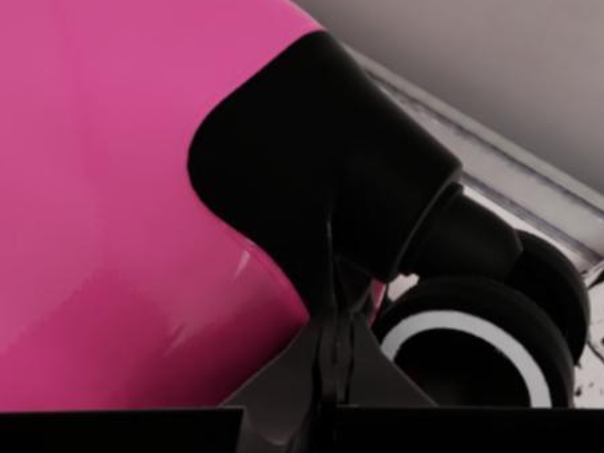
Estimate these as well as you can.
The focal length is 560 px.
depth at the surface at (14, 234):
11.8 cm
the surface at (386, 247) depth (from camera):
13.7 cm
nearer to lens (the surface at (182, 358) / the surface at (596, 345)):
The surface at (182, 358)
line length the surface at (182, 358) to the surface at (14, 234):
4.2 cm
